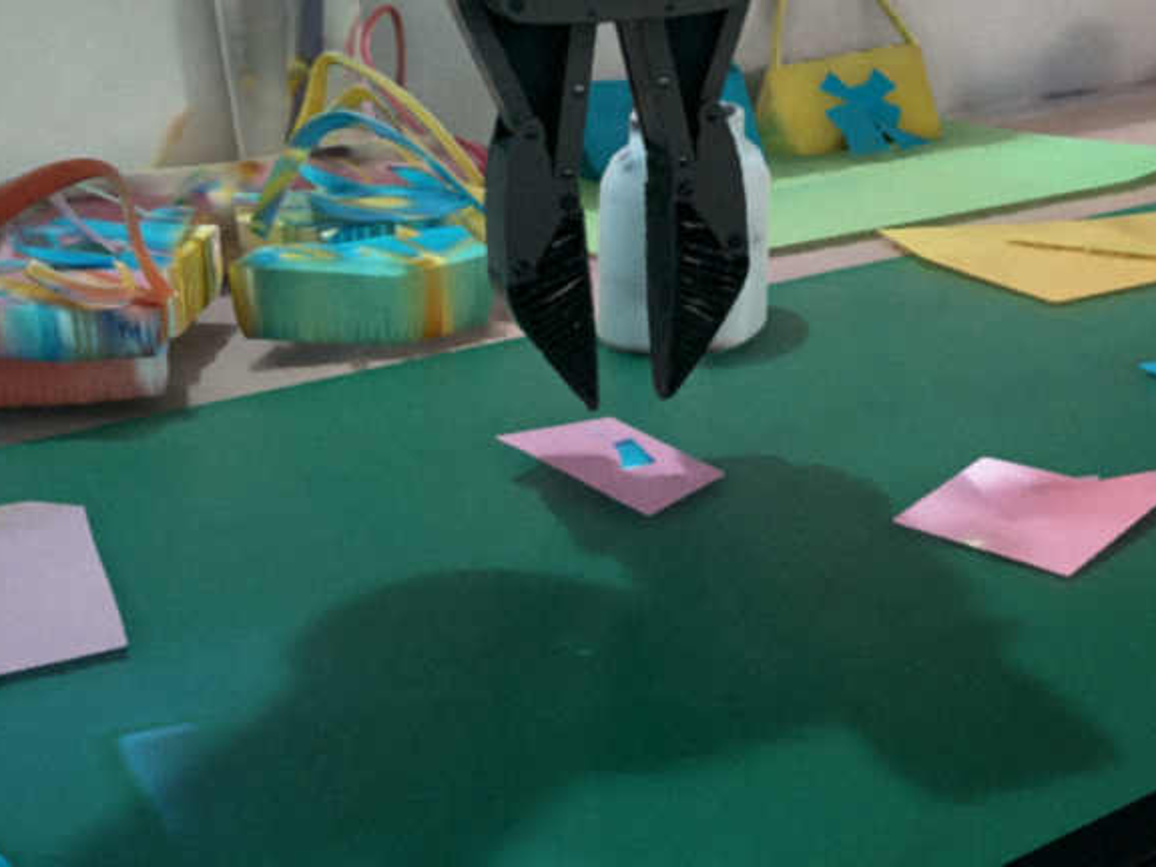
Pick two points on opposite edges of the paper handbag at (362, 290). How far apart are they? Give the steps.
Actual size ≈ 4.5 cm
Edges: (354, 241), (371, 345)
Size in pixels = √((371 − 354)² + (345 − 241)²) = 105 px
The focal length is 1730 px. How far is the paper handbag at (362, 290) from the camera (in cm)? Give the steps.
Depth = focal length × actual size / size in pixels = 1730 × 4.5 / 105 = 74.1 cm
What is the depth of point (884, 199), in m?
0.919
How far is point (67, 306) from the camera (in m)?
0.613
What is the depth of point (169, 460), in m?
0.592
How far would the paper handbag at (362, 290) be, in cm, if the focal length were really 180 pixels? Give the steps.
Depth = focal length × actual size / size in pixels = 180 × 4.5 / 105 = 7.7 cm
